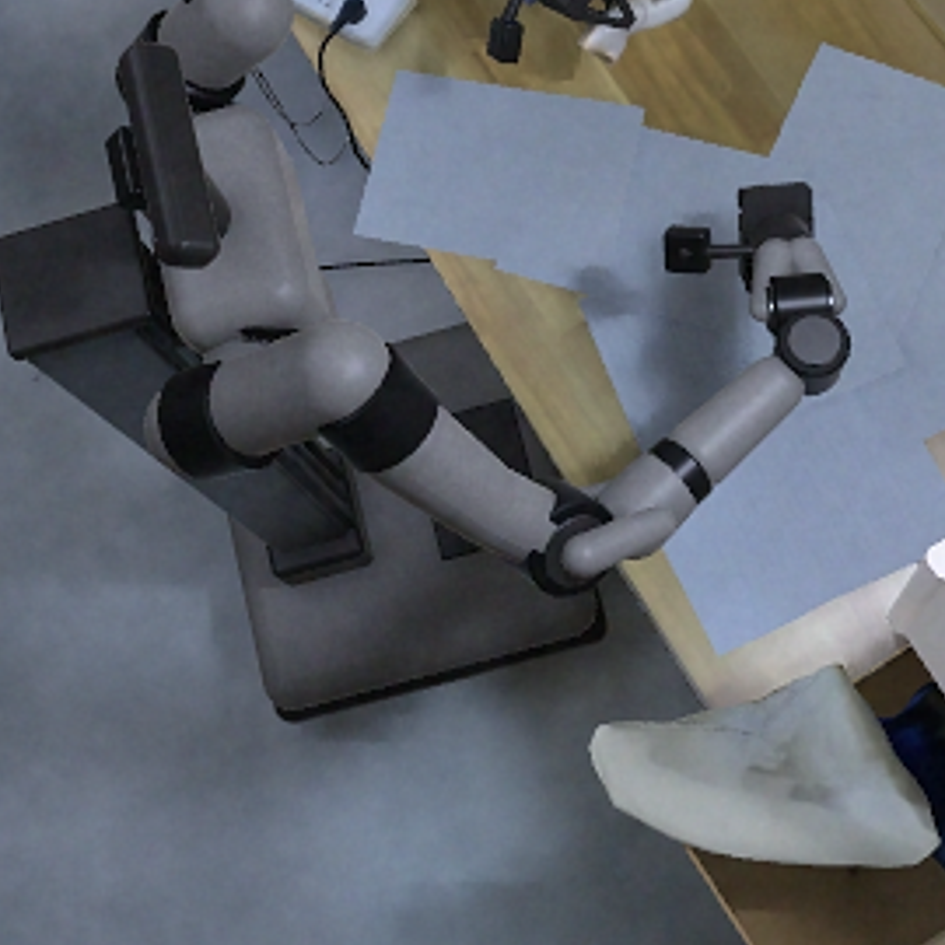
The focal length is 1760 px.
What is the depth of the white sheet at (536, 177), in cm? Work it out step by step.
Actual size ≈ 29.6 cm
Edge pixels: (374, 150), (625, 193)
Apparent size = √((625 - 374)² + (193 - 150)²) = 255 px
Distance = focal length · actual size / apparent size = 1760 · 29.6 / 255 = 204.3 cm
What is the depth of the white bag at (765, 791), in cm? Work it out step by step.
Actual size ≈ 24.0 cm
Edge pixels: (644, 824), (895, 757)
Apparent size = √((895 - 644)² + (824 - 757)²) = 260 px
Distance = focal length · actual size / apparent size = 1760 · 24.0 / 260 = 162.5 cm
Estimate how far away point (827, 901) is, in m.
1.755
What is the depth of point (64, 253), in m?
1.477
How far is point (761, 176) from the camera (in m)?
1.958
